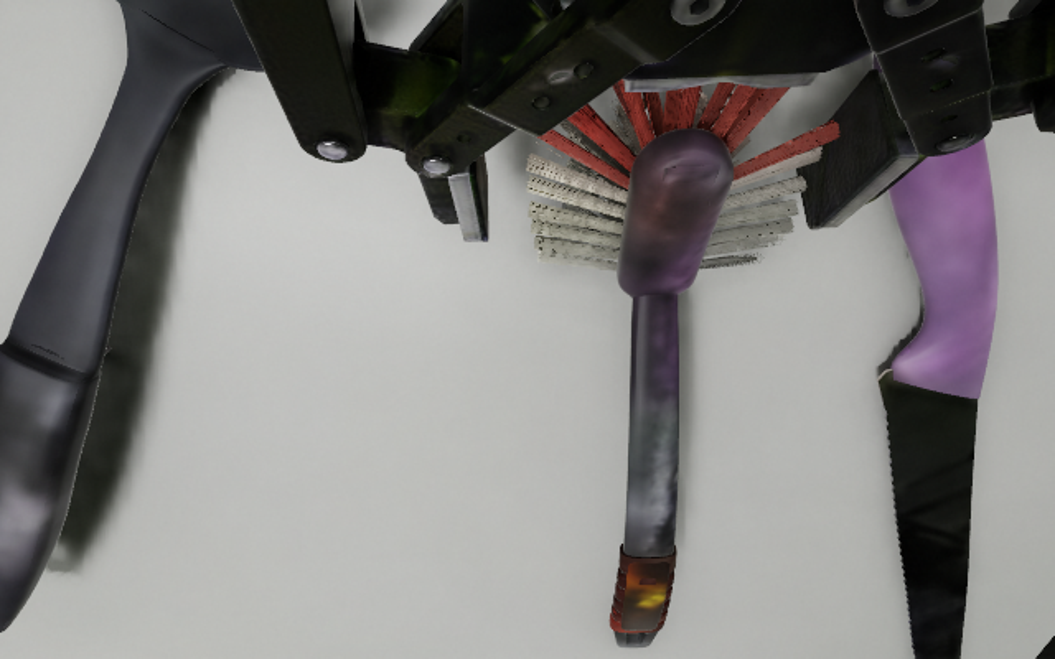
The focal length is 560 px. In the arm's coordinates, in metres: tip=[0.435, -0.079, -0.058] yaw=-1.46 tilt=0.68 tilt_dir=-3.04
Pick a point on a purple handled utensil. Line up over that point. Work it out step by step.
Purple handled utensil: pixel (953, 338)
Going straight down, the gripper lands at: (629, 211)
Gap right in the image ≈ 0.115 m
Gap up in the image ≈ -0.049 m
Image right, in the arm's axes = (cos(yaw), sin(yaw)) = (cos(-1.46), sin(-1.46)) = (0.111, -0.994)
Image up, in the arm's axes = (-sin(yaw), cos(yaw)) = (0.994, 0.111)
Move = gap right · image right + gap up · image up = 0.115 · (0.111, -0.994) + (-0.049) · (0.994, 0.111) = (-0.036, -0.120) m
Target = tip + move = (0.435, -0.079) + (-0.036, -0.120) = (0.399, -0.199) m
Distance to move = √((-0.036)² + (-0.120)²) = 0.125 m
Lined up to begin with (within 0.02 m)? 0.125 ≥ 0.02, so no
